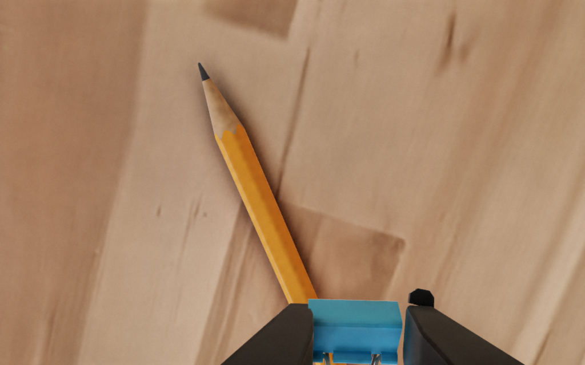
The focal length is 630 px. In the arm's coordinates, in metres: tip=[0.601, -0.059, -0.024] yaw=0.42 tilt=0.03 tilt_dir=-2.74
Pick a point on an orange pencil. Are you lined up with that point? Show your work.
Orange pencil: pixel (233, 143)
Spot straight below the gripper: (343, 220)
Error right in the image ≈ -0.028 m
Error up in the image ≈ 0.021 m
Image right, in the arm's axes = (cos(yaw), sin(yaw)) = (cos(0.42), sin(0.42)) = (0.913, 0.408)
Image up, in the arm's axes = (-sin(yaw), cos(yaw)) = (-0.408, 0.913)
Move = error right · image right + error up · image up = -0.028 · (0.913, 0.408) + 0.021 · (-0.408, 0.913) = (-0.034, 0.008) m
New position = tip + move = (0.601, -0.059) + (-0.034, 0.008) = (0.567, -0.051) m
Distance to move = √((-0.034)² + 0.008²) = 0.035 m
Lined up (within 0.02 m)? 0.035 ≥ 0.02, so no
